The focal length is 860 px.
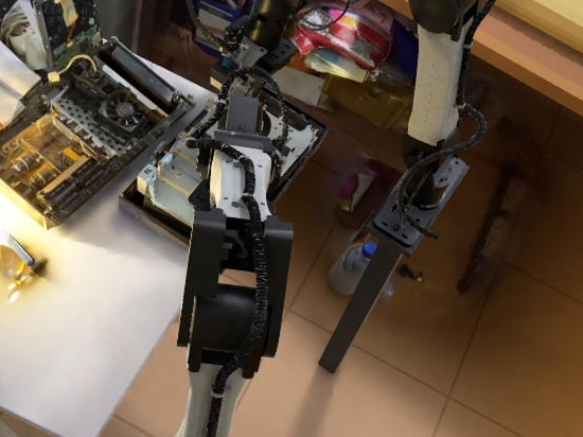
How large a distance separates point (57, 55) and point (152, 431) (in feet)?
2.699

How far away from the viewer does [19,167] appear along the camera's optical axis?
48.78 inches

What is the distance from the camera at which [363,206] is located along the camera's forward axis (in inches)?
85.34

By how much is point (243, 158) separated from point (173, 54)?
1461 mm

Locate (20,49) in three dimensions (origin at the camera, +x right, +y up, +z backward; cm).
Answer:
(-42.2, 26.4, -133.4)

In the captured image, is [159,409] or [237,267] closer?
[237,267]

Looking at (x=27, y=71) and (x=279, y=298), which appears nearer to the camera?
(x=279, y=298)

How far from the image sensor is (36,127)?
1.294 metres

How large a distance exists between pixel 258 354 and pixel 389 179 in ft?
4.883

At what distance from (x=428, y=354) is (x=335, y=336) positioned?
0.314 metres

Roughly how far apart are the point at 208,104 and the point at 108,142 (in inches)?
6.50

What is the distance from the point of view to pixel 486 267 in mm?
2157

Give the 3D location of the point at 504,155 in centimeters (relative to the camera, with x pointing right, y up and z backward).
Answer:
(57.4, 17.0, -235.7)

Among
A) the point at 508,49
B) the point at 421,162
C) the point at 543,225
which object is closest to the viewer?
the point at 421,162

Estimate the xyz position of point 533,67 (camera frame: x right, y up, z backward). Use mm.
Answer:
(418, 261, -1511)

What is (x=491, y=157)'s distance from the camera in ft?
7.687

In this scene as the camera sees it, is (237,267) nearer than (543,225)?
Yes

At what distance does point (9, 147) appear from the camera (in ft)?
4.132

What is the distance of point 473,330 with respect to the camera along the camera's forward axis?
205.8 centimetres

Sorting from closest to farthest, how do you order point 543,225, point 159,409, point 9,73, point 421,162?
1. point 421,162
2. point 9,73
3. point 159,409
4. point 543,225

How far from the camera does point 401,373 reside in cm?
195.8

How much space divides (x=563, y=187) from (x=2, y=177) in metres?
1.609

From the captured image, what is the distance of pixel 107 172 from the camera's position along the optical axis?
1253 millimetres
